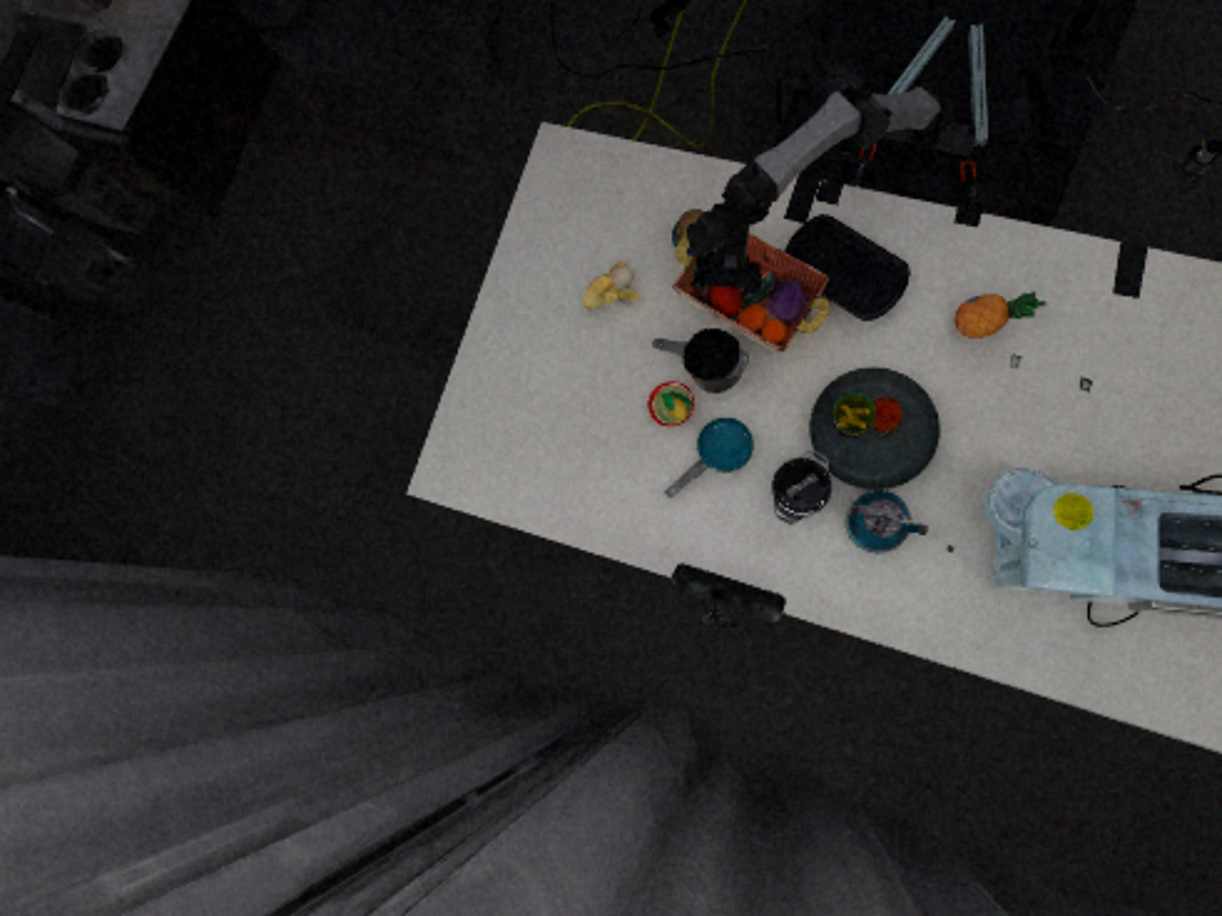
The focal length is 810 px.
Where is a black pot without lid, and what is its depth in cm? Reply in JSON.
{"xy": [722, 359], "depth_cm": 170.0}
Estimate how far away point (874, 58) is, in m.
1.771
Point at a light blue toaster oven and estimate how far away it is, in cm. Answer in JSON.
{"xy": [1086, 526], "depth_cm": 133.8}
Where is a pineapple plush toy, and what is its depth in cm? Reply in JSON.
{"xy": [976, 317], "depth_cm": 156.9}
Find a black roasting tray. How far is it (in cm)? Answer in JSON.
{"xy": [817, 242], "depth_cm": 171.9}
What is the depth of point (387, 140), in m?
2.837
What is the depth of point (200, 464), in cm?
270.8
